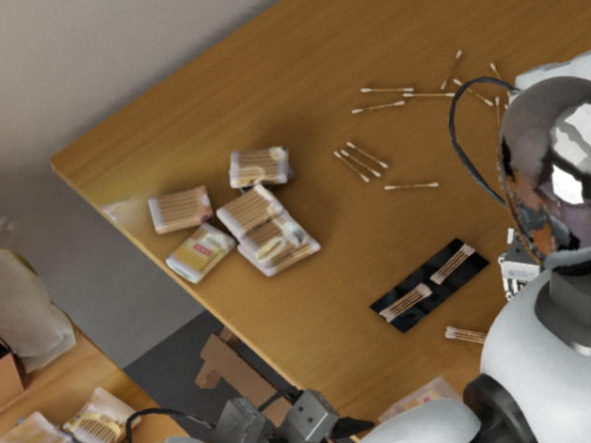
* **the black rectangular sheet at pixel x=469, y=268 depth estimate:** 4.3 meters
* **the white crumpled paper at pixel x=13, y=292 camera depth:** 4.3 meters
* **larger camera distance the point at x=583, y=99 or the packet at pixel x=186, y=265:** The packet at pixel x=186, y=265
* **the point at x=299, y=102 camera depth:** 4.5 meters
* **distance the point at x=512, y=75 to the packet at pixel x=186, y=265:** 0.5 meters
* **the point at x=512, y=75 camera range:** 4.4 meters
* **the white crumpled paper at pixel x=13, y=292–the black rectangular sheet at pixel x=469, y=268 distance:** 0.6 meters
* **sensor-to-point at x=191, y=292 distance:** 4.3 meters
